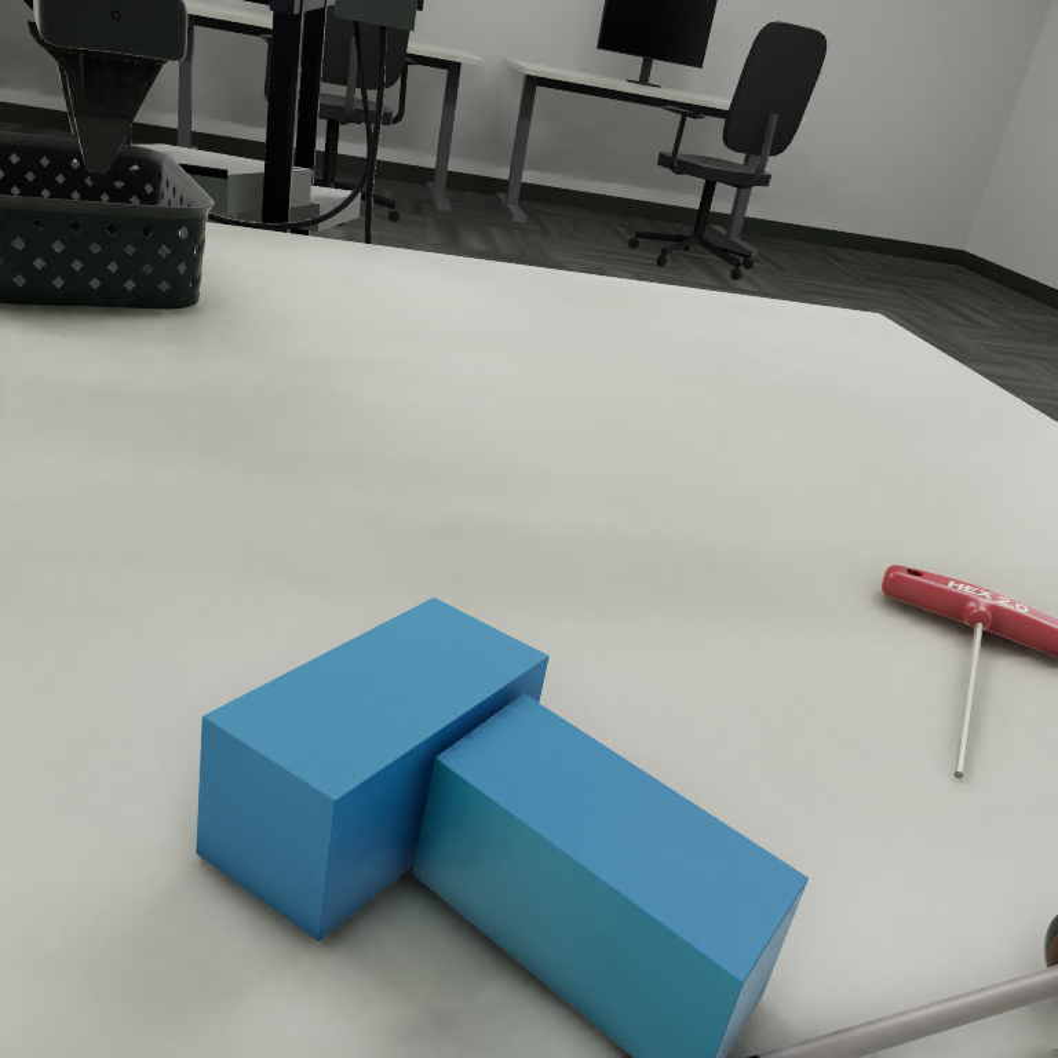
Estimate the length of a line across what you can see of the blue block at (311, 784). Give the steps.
True size ≈ 8.8 cm
Endpoints: (236, 882), (450, 606)
Size in pixels = √((450 − 236)² + (882 − 606)²) = 349 px
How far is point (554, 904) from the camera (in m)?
0.221
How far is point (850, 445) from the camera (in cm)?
60.9
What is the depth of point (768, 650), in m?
0.379
